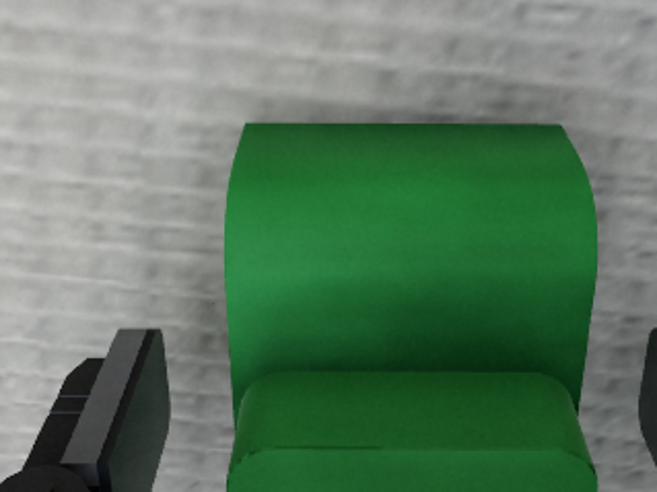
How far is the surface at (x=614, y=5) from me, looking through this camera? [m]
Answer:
roughly 0.169m
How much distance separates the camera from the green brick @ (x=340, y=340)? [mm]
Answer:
roughly 161mm
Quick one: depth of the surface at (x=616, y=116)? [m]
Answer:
roughly 0.180m
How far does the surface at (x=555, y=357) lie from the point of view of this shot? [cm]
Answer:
roughly 16.2cm
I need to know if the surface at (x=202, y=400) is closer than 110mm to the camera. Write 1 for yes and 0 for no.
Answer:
0
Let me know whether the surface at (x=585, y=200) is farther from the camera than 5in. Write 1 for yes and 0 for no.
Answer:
1
